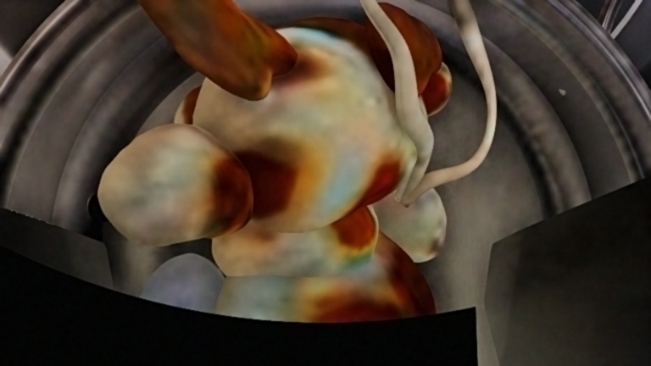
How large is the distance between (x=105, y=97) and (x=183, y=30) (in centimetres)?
5.1

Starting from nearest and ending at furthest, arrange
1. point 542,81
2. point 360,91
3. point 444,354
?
1. point 444,354
2. point 360,91
3. point 542,81

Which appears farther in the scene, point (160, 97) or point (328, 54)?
point (160, 97)

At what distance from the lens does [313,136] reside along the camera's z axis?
9.1 centimetres

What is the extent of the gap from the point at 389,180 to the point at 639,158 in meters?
0.034

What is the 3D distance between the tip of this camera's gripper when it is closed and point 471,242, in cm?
3.1

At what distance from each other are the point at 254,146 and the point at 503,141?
5.3 cm

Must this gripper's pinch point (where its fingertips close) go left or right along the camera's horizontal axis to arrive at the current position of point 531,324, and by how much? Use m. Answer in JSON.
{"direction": "right", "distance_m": 0.029}

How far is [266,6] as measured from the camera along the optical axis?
12.5 centimetres

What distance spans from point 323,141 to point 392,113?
0.41 inches

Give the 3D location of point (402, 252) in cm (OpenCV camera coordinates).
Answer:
(1.1, 1.0, 11.3)

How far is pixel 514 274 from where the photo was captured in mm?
101

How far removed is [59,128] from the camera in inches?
4.51

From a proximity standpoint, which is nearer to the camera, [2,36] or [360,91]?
[360,91]

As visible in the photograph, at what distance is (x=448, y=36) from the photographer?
0.126m

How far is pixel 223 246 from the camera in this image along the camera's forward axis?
100 millimetres

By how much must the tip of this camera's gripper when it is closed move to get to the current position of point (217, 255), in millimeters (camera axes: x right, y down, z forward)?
(-10, -4, -14)

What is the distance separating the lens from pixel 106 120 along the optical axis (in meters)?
0.127

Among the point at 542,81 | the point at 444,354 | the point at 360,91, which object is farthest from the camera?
the point at 542,81

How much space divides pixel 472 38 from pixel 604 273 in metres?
0.046

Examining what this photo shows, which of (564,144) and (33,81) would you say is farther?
(564,144)

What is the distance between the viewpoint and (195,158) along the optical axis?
0.287 ft

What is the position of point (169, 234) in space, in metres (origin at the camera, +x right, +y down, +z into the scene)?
(-0.017, 0.006, 0.088)

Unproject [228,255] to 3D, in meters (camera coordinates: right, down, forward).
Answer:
(-0.012, 0.009, 0.100)

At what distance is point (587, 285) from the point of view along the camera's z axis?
0.250 ft

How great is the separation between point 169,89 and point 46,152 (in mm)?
23
